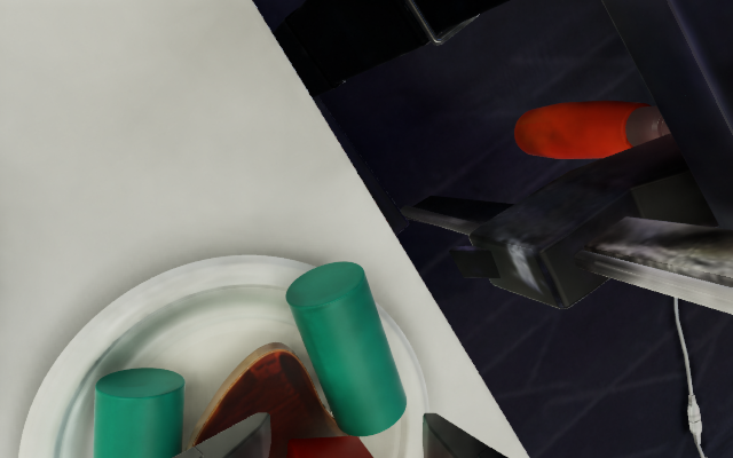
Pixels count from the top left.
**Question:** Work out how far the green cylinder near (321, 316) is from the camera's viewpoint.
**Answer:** 7.9 in

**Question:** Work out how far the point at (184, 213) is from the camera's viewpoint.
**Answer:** 8.9 in

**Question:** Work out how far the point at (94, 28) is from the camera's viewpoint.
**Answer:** 8.3 in

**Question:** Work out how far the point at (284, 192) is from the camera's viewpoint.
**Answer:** 9.4 in

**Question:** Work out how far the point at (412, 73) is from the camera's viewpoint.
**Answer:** 41.0 in

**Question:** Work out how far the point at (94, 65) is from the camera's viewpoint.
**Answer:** 8.3 in

